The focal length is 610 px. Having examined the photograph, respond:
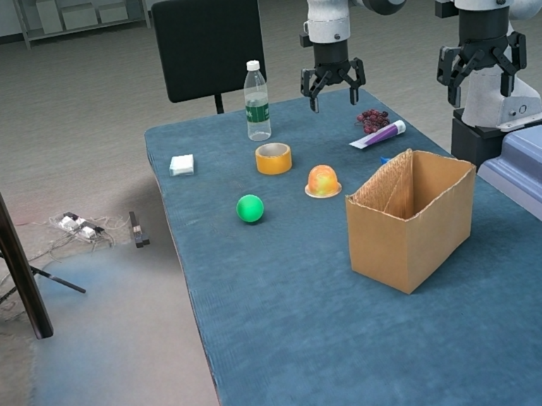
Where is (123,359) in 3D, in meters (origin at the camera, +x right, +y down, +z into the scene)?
(-0.504, 0.535, 2.084)

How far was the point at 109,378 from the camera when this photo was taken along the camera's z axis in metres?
2.010

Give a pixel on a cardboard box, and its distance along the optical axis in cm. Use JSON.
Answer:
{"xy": [384, 246], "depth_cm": 105.7}

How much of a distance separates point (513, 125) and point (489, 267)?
60.7 cm

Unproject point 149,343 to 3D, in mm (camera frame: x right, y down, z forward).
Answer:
(-425, 495, 2137)

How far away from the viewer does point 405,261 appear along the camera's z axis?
3.406 feet

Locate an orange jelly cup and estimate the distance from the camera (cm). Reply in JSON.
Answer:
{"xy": [317, 185], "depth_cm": 139.7}

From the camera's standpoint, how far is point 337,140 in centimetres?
165.8

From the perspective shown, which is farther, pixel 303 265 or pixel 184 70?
pixel 184 70

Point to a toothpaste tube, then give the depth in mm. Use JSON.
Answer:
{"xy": [382, 135], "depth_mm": 1603}

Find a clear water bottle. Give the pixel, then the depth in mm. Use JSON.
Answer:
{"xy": [254, 88], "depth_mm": 1624}

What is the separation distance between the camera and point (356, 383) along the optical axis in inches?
35.86

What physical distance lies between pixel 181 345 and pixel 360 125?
3.266ft

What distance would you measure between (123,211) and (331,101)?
145.6cm

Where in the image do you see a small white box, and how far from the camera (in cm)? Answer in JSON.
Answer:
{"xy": [176, 168], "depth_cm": 157.2}

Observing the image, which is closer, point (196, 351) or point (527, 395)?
point (527, 395)

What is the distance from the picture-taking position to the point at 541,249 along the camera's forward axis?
114.4cm

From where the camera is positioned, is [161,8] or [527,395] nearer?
[527,395]

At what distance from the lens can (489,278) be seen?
42.77 inches

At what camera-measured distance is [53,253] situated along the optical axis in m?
2.718

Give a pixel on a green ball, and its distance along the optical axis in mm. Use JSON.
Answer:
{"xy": [252, 204], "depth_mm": 1308}

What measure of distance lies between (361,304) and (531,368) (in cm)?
28.8

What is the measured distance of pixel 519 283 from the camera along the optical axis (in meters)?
1.067
